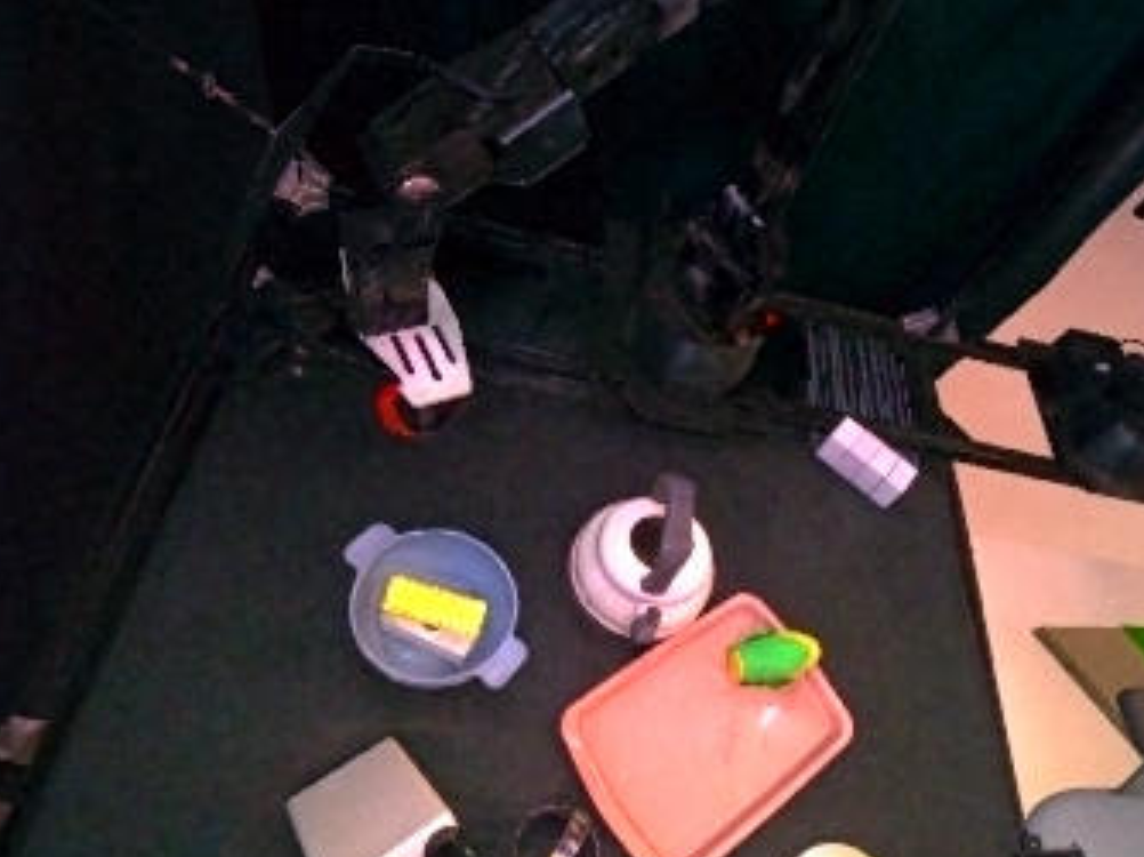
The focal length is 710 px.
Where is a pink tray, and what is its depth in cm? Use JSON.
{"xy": [679, 776], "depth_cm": 54.7}
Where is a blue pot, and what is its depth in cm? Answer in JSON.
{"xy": [481, 563], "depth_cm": 56.7}
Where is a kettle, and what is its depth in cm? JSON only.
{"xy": [662, 570], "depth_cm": 51.8}
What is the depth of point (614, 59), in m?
0.38
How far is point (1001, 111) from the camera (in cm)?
65.0
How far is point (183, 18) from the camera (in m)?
0.50
